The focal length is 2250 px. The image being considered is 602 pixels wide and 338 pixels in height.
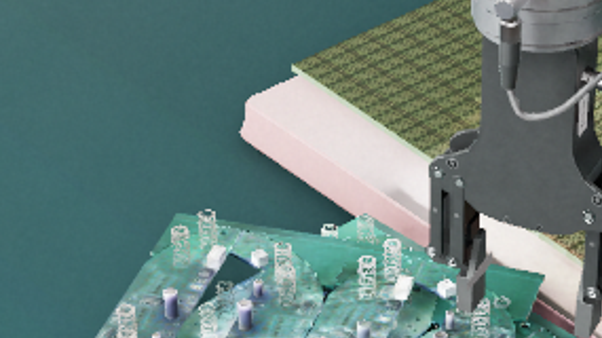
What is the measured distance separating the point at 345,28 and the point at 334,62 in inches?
3.56

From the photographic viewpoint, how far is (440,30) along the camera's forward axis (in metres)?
1.33

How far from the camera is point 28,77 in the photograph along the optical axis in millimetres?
1362

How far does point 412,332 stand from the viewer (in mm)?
1104

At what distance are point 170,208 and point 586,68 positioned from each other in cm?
38.0

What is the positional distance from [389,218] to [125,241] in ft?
0.47

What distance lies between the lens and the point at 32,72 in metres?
1.37

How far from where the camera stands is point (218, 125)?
1310mm

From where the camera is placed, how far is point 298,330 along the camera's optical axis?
1.08 meters

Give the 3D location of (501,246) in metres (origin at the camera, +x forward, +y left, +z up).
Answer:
(1.161, -0.104, -0.040)

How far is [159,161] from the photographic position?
50.49 inches

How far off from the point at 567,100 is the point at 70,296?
36.2 centimetres

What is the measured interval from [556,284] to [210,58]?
0.33 m

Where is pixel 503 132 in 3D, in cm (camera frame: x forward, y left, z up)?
(94.5, -8.5, 1.6)

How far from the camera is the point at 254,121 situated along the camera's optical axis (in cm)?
128.2

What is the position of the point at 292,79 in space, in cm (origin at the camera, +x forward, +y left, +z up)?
(130.1, 0.5, 5.2)

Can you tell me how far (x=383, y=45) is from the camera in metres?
1.32
